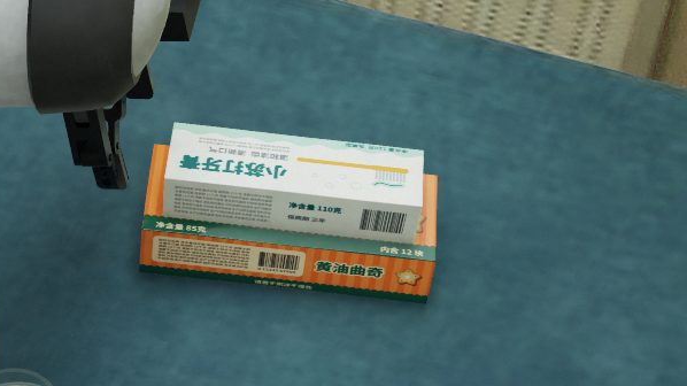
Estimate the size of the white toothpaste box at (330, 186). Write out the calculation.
True size ≈ 19.1 cm
Endpoints: (165, 168), (422, 197)
Size in pixels = sqrt((422 - 165)^2 + (197 - 168)^2) = 259 px
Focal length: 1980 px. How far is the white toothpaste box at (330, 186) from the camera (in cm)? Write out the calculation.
Depth = focal length * true size / size in pixels = 1980 * 19.1 / 259 = 146.0 cm
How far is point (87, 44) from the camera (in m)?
0.75
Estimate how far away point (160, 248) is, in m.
1.49
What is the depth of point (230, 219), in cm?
148.3
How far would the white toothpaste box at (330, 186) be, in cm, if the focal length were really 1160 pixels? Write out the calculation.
Depth = focal length * true size / size in pixels = 1160 * 19.1 / 259 = 85.5 cm
